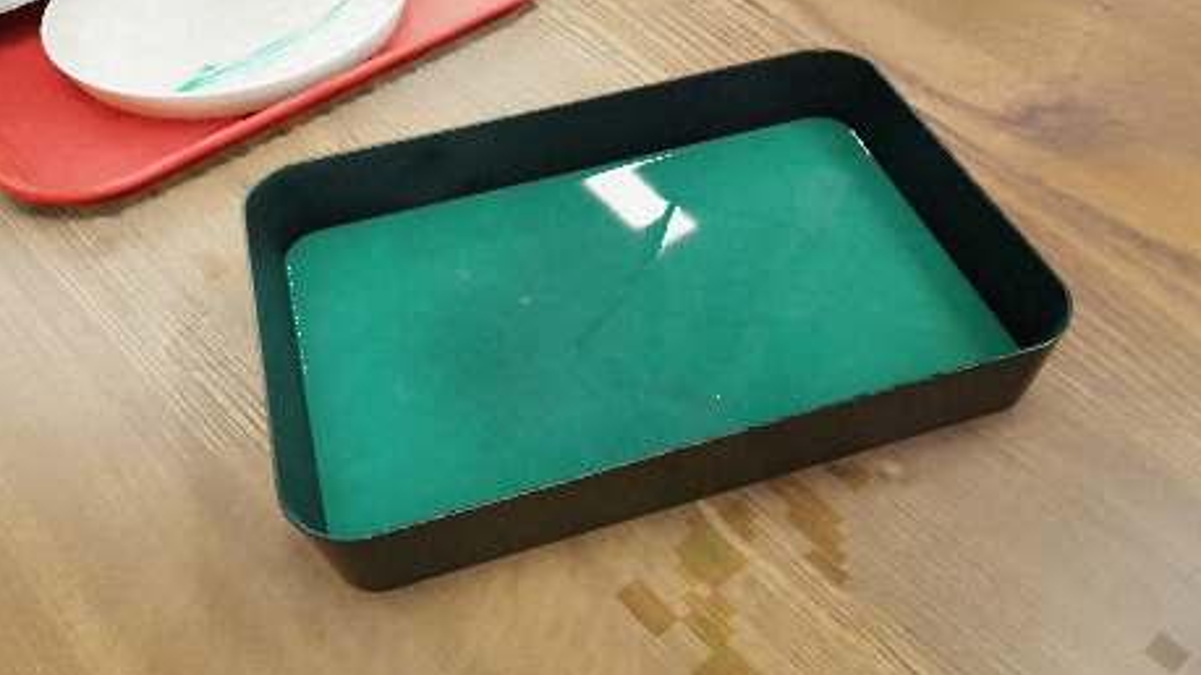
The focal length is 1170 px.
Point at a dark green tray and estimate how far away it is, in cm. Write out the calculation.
Pixel: (548, 283)
Edges: (264, 399), (983, 189)
Size in the image = sqrt((983 - 264)^2 + (399 - 189)^2) = 749 px
Physical size: about 27.3 cm
Depth = focal length * physical size / size in the image = 1170 * 27.3 / 749 = 42.6 cm
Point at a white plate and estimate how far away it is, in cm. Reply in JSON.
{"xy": [234, 17], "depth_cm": 61.4}
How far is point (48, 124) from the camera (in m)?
0.558
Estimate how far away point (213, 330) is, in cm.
45.9
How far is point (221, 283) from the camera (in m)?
0.478
